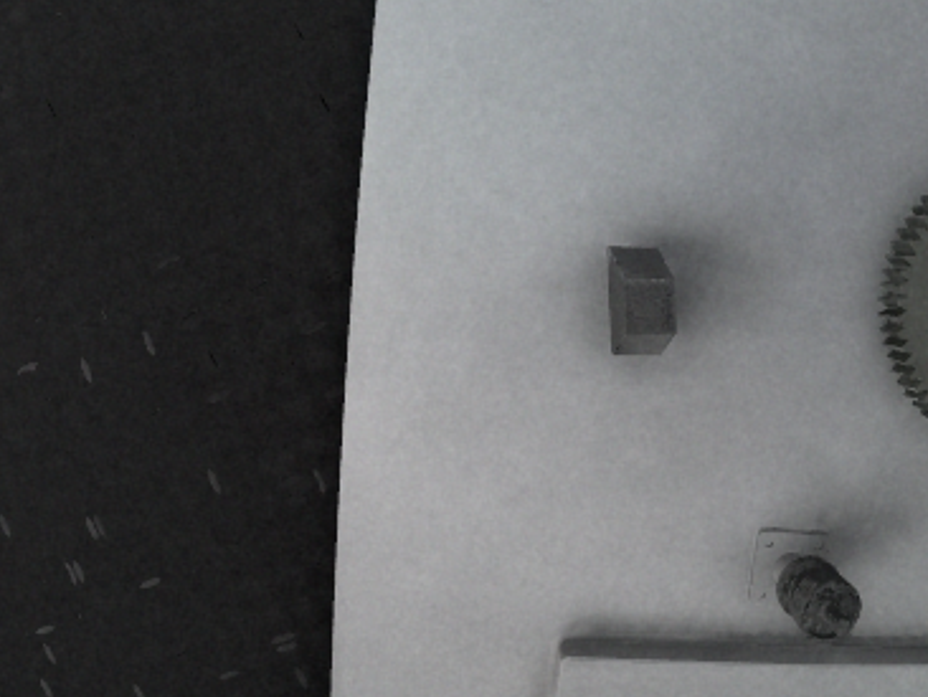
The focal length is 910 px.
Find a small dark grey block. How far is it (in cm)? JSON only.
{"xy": [655, 325], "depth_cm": 15.7}
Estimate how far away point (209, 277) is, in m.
0.188
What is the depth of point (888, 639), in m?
0.197
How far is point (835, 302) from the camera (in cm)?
18.3
